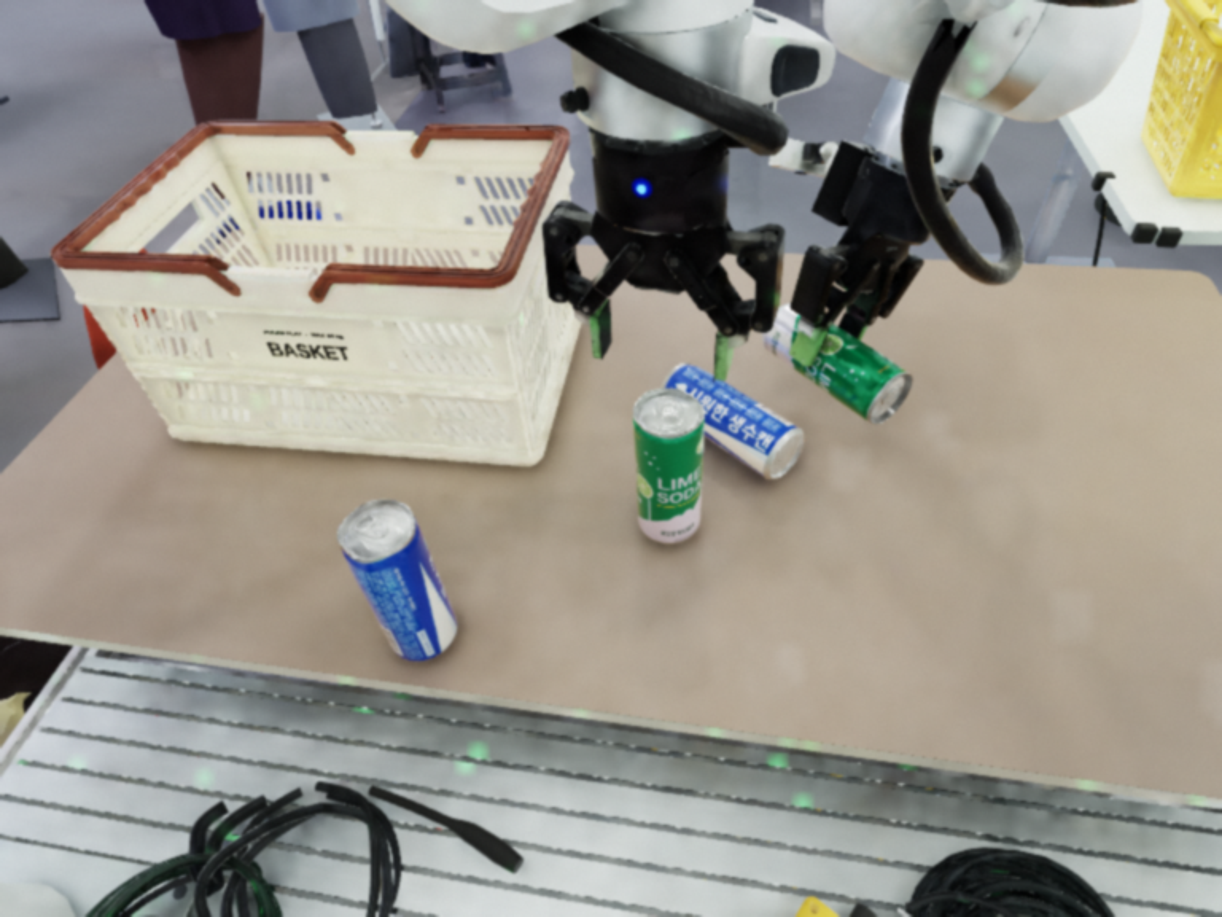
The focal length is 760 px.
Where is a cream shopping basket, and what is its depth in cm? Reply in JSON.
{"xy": [476, 379], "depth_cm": 63.6}
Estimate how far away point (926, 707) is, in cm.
52.9
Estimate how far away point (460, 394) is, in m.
0.645
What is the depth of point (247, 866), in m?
0.584
